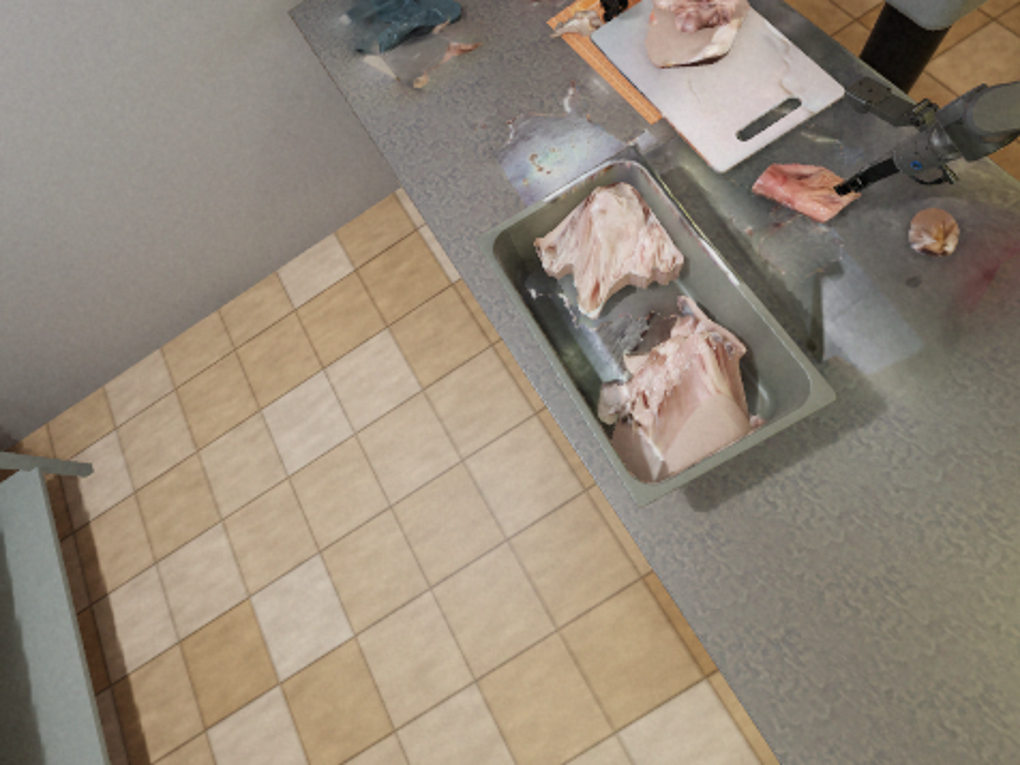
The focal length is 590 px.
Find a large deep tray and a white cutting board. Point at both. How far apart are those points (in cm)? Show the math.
Large deep tray: at (804, 393), depth: about 85.3 cm
White cutting board: at (699, 101), depth: about 119.3 cm
Difference across the image: about 55.9 cm
Depth difference = 119.3 - 85.3 = 34.0 cm
Straight-line distance = sqrt(difference across the image^2 + depth difference^2) = sqrt(55.9^2 + 34.0^2) = 65.4 cm
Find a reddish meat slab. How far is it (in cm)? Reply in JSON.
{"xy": [802, 185], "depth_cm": 107.2}
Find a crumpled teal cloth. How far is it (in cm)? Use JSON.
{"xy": [425, 11], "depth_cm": 143.7}
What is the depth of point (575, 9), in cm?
135.8
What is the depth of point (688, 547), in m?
0.95
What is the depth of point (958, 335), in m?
0.95
